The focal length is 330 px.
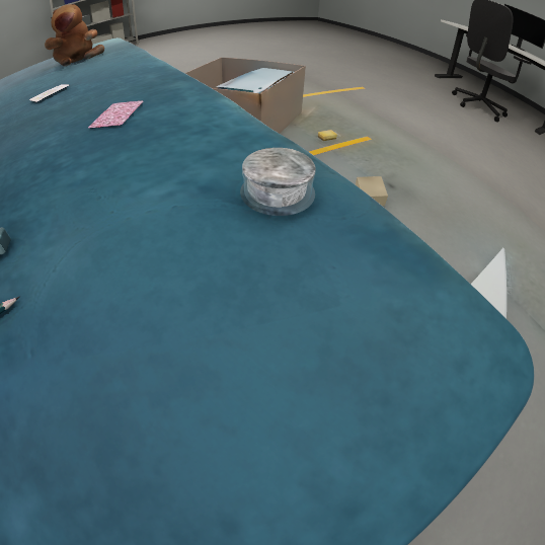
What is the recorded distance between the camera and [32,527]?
0.351 feet

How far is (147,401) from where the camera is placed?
16.5 centimetres

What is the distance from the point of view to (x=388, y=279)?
0.735 feet

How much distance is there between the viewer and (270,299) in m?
0.212

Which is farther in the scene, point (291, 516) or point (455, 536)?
point (455, 536)

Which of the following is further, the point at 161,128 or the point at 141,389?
the point at 161,128

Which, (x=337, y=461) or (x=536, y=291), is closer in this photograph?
(x=337, y=461)

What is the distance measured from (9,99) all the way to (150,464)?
874 mm

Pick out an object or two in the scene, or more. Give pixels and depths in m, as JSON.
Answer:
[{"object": "brown plush animal", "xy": [72, 35], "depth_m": 0.616}, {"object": "small clear plastic container", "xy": [284, 207], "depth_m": 0.260}, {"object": "mottled pink card", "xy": [120, 118], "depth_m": 0.387}]

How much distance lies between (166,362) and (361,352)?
11.6 centimetres

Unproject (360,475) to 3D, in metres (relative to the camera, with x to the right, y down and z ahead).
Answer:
(0.044, 0.106, 0.142)

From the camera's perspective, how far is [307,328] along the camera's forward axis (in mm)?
199

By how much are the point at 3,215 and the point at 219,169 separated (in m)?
0.244

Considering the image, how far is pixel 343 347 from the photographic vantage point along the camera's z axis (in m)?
0.190

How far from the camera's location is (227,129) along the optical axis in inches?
14.20

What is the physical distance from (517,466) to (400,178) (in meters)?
1.408

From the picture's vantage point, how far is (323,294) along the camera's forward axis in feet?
0.706

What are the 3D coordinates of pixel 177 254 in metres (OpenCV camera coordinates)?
(-0.070, -0.013, 0.234)
